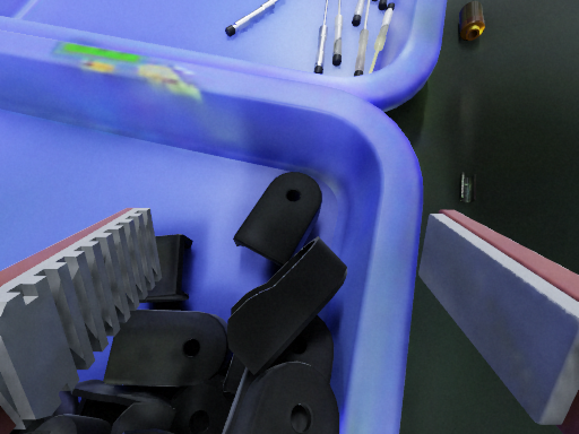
The stepped rod seen at (381, 36) sits 184 millimeters from the camera.
As the crow flies, point (172, 344) to the stepped rod seen at (381, 36) is 210 millimeters.
The z-distance from the camera to point (32, 95) is 167 millimeters.
Point (166, 175) lies at roughly 158 millimeters from the camera.
Point (172, 133) lies at roughly 162 millimeters from the camera.
